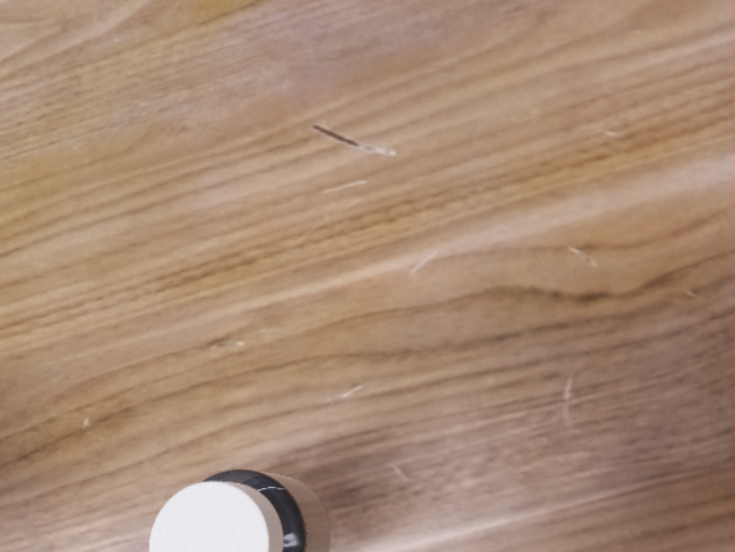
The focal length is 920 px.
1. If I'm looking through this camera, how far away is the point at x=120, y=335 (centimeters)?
38
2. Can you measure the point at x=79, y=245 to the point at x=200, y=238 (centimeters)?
5
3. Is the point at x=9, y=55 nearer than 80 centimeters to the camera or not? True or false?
true
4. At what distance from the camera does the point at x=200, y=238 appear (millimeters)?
387
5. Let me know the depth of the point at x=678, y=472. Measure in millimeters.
338
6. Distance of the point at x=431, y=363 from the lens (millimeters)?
361
